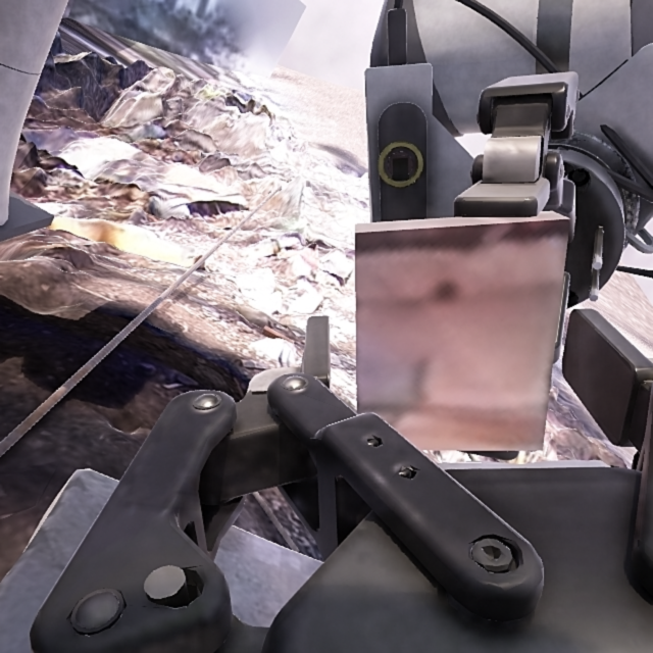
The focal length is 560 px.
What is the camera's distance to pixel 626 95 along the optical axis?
0.272 m

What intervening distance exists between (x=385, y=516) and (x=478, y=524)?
0.014 meters

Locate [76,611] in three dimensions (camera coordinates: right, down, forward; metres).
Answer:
(-0.031, 0.035, 0.069)

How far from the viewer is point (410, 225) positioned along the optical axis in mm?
142

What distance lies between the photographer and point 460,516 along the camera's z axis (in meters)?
0.076

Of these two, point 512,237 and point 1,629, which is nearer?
point 512,237

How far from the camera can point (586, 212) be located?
24.5 cm

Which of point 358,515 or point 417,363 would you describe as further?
point 417,363

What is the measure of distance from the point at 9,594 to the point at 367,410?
0.168m

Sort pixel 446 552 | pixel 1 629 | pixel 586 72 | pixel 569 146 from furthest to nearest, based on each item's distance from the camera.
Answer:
1. pixel 586 72
2. pixel 569 146
3. pixel 1 629
4. pixel 446 552

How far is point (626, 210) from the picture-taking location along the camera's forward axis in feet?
0.946

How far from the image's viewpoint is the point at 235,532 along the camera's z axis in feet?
1.034

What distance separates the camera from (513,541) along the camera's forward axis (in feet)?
0.237

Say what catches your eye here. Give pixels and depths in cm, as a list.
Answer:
- small wood offcut [501,278]: 14.4 cm
- long grey rod [15,436]: 44.8 cm

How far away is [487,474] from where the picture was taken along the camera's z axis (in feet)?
0.306

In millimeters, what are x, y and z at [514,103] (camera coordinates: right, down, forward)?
(59, -70, 176)

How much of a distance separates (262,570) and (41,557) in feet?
0.360
